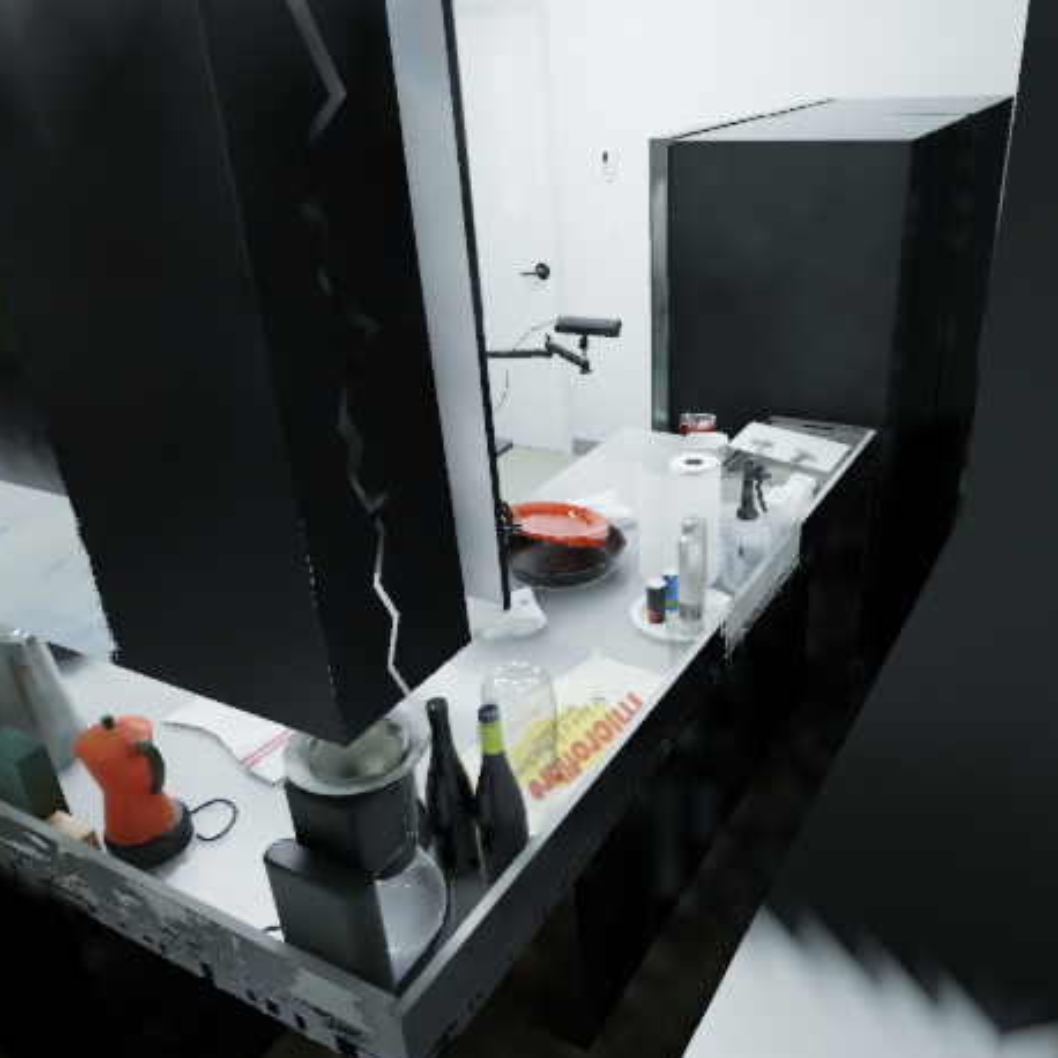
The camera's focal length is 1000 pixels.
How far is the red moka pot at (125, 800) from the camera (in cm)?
160.8
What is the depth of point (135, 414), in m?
0.927
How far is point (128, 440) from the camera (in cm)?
94.9
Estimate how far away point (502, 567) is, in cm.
117.8
